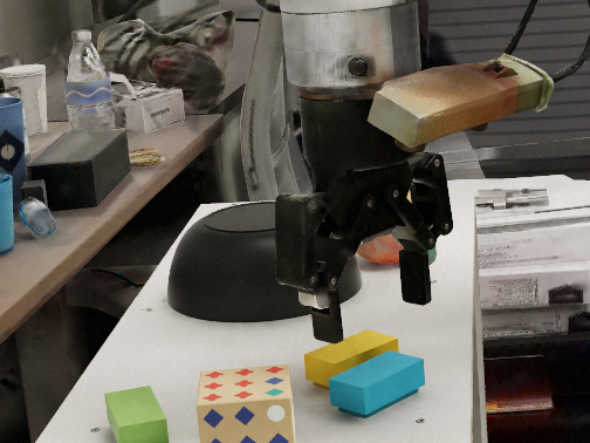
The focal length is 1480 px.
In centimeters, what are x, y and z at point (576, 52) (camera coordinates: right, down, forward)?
(48.7, -29.2, 255.8)

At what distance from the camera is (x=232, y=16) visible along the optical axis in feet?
8.845

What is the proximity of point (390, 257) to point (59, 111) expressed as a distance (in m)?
1.480

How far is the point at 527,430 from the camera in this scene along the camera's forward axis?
209.2 cm

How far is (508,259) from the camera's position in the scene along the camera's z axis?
203.6cm

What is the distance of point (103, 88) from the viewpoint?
218.1 cm

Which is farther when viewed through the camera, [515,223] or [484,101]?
[515,223]

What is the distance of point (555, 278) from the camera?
2005 mm

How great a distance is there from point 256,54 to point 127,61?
1.402 ft

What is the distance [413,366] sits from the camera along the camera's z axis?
1027 mm

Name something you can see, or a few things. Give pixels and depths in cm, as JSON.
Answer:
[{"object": "blue building block toy", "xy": [362, 399], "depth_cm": 99.4}, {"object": "dark carton", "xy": [105, 162], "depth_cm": 201.5}, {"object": "light wood cube", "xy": [265, 428], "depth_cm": 90.2}]

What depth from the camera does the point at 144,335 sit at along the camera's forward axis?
3.951 ft

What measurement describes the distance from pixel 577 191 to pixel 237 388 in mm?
1309

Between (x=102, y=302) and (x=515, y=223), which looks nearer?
(x=515, y=223)

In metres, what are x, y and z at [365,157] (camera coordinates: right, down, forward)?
(0.045, -0.041, 0.945)

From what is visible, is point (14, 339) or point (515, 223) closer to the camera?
point (515, 223)

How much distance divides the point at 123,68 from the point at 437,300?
1.521 meters

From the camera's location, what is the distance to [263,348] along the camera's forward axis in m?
1.152
